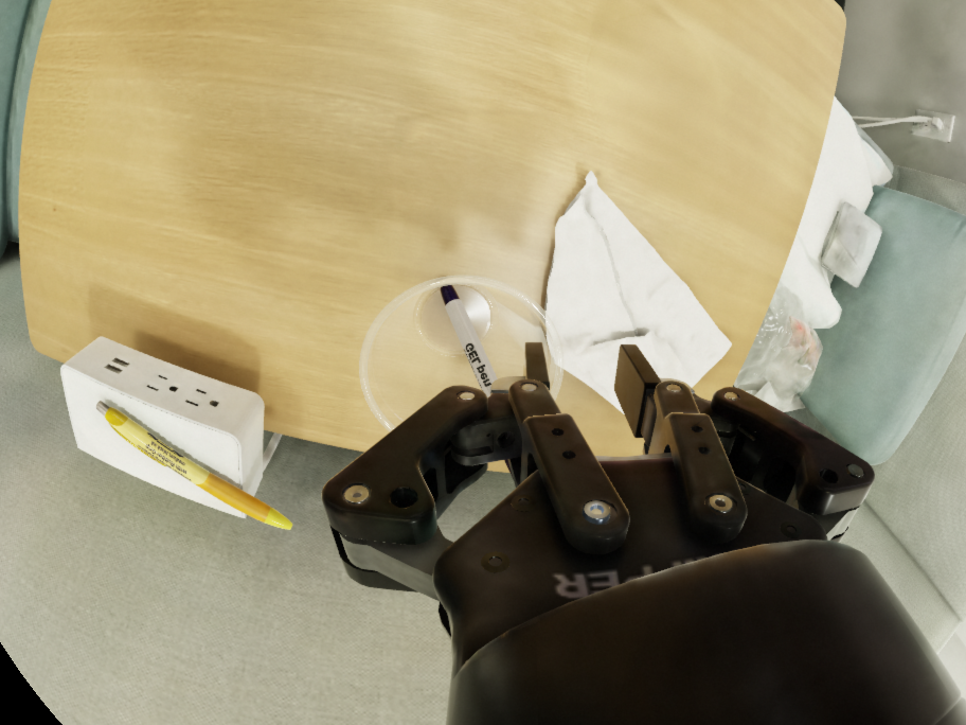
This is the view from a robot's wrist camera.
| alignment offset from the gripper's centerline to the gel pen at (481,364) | left by 44 millimetres, then down by 23 millimetres |
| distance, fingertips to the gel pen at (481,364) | 69 millimetres |
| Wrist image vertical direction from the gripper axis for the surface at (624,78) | up |
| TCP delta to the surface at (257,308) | left by 194 millimetres, then up by 1 millimetre, then forward by 76 millimetres |
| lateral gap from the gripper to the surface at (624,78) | right by 43 millimetres |
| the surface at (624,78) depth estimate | 227 millimetres |
